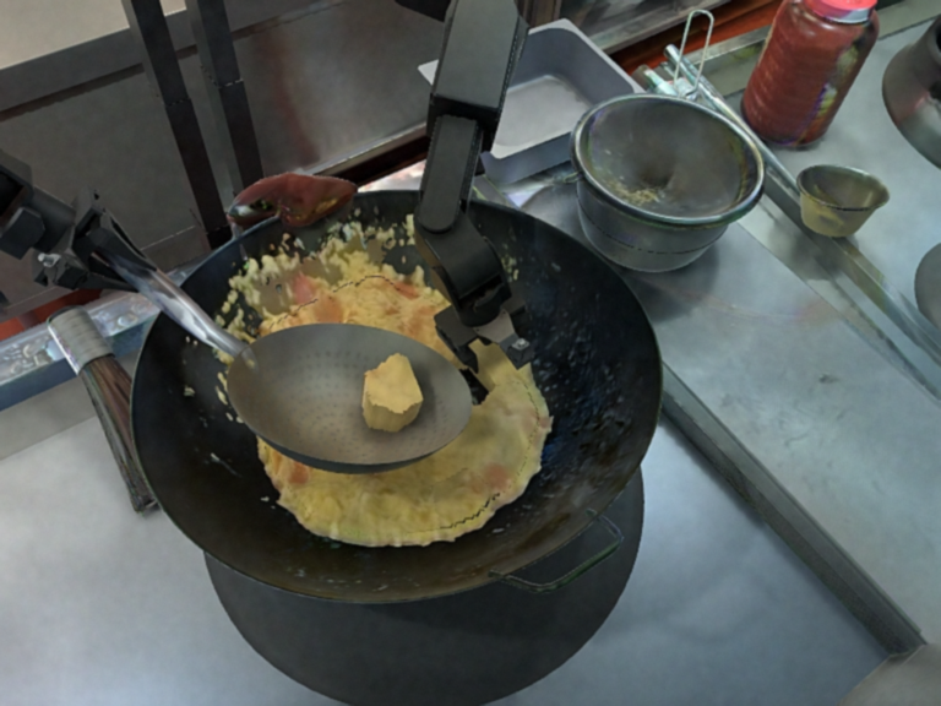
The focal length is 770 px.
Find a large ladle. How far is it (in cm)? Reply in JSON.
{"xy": [277, 394], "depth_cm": 89.8}
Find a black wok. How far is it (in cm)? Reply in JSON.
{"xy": [599, 353], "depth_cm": 95.9}
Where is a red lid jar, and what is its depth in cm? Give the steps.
Pixel: (815, 59)
Opposite edges: (776, 143), (829, 19)
Apparent span = √((829 − 776)² + (143 − 19)²) = 135 px
Real span ≈ 23.8 cm
Depth = focal length × real span ÷ apparent span = 770 × 23.8 ÷ 135 = 135.7 cm
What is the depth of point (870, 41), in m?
1.318
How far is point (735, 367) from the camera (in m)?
1.151
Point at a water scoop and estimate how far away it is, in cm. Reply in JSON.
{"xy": [822, 208], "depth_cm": 124.9}
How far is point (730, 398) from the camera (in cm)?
111.9
